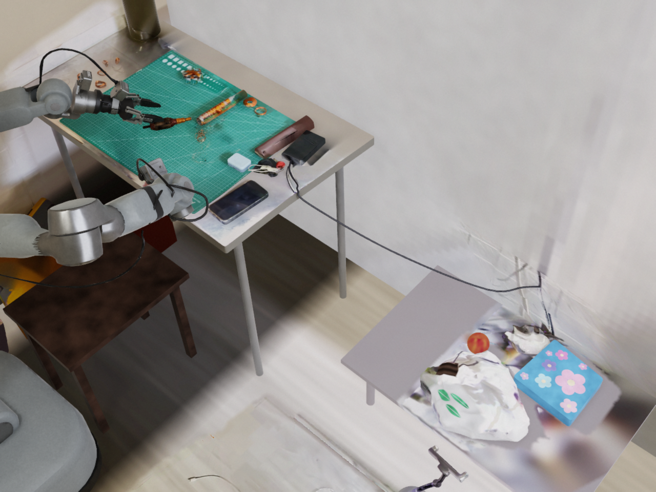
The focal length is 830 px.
What distance separates the phone holder at [448, 467] from the camera? (in feet) Round it. Write numbers in words.
seven feet

I'd like the distance from the camera to the white plastic bag at [478, 411]. (in feet) Round it. Write numbers in words.
eight feet

Work out whether the long reddish-brown bar at [266, 149] or the dark bottle at [141, 27] is the more distant one.
the dark bottle

Give me the range from the camera to the black phone at [252, 198]. (in feet) Round it. Write numbers in words.
seven feet

